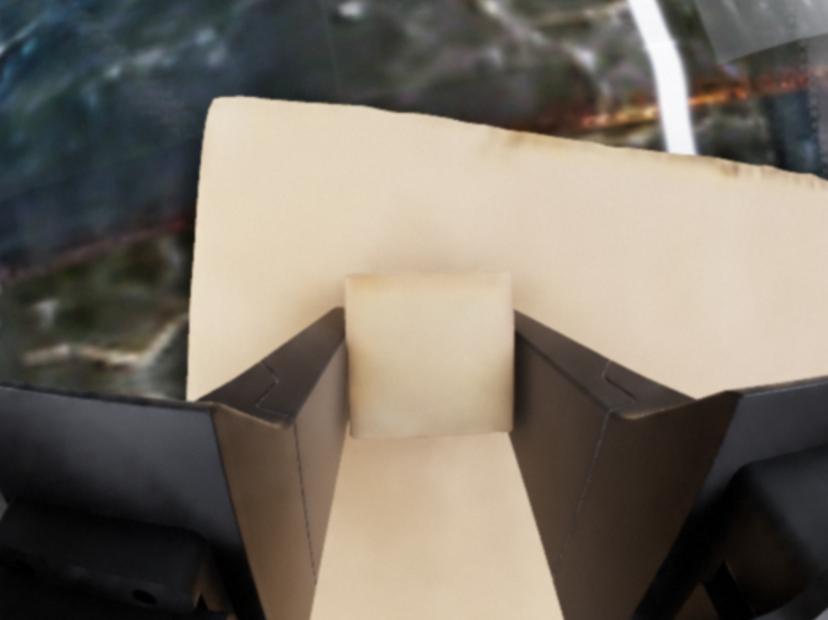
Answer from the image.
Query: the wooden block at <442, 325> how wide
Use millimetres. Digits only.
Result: 30
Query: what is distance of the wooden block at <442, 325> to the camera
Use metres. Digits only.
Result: 0.091
